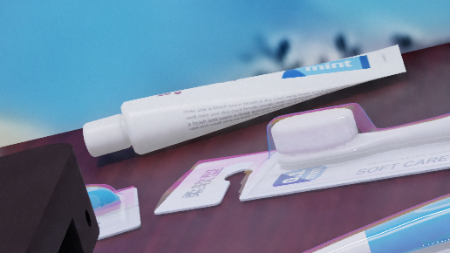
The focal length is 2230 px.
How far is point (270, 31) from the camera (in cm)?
76.6
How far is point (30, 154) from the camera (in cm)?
31.3
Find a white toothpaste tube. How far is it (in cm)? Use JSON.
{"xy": [201, 116], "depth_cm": 72.4}
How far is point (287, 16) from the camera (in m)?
0.763
